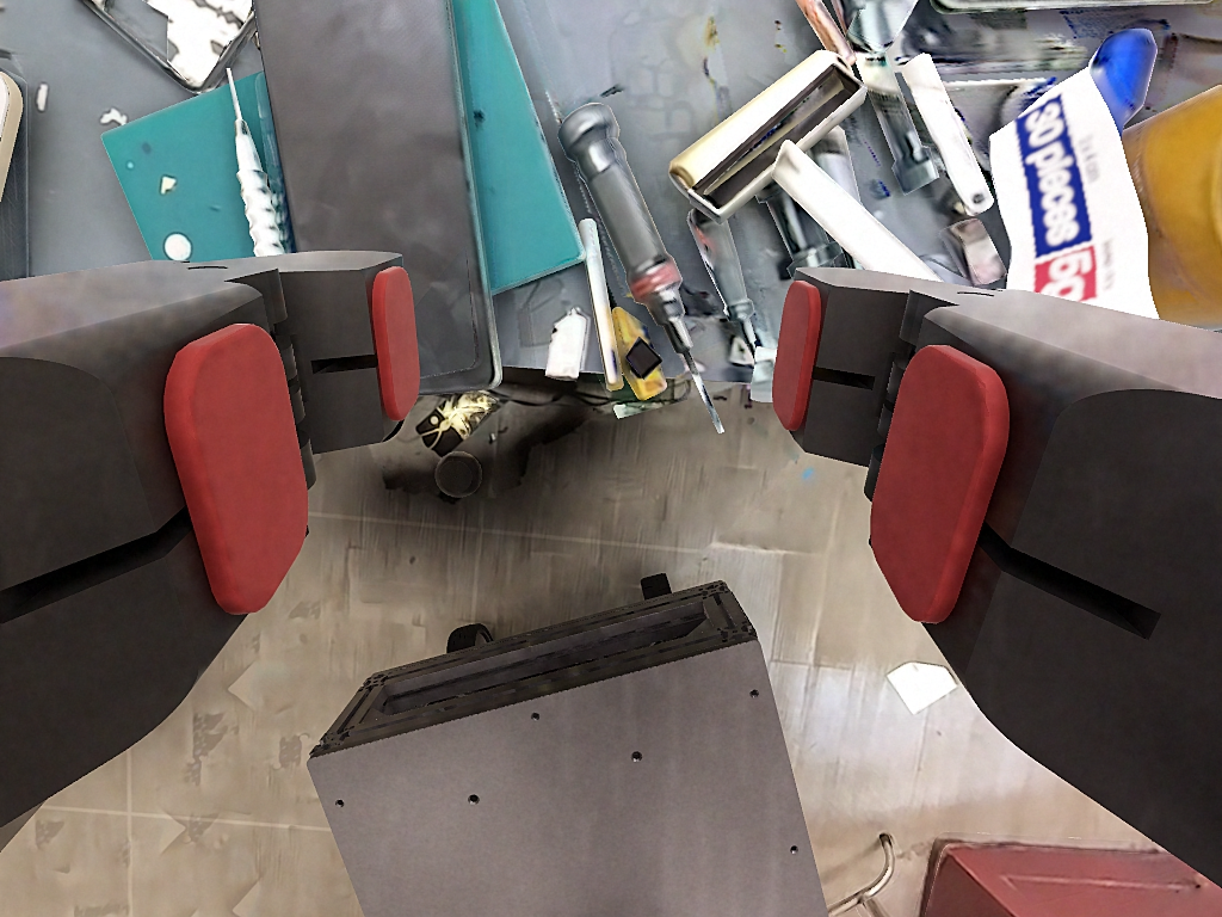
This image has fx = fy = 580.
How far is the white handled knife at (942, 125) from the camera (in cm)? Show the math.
Actual size ≈ 6.5 cm
Edge pixels: (913, 58), (981, 212)
Size in the image = √((981 - 913)² + (212 - 58)²) = 168 px
Depth = focal length × actual size / size in the image = 580 × 6.5 / 168 = 22.4 cm
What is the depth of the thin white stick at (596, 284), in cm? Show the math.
Actual size ≈ 7.3 cm
Edge pixels: (585, 218), (615, 390)
Size in the image = √((615 - 585)² + (390 - 218)²) = 175 px
Depth = focal length × actual size / size in the image = 580 × 7.3 / 175 = 24.2 cm
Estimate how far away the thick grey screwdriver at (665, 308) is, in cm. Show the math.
Actual size ≈ 14.2 cm
Edge pixels: (577, 108), (721, 432)
Size in the image = √((721 - 577)² + (432 - 108)²) = 355 px
Depth = focal length × actual size / size in the image = 580 × 14.2 / 355 = 23.2 cm
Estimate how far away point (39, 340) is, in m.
0.050
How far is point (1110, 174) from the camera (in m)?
0.223
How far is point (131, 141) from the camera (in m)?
0.231
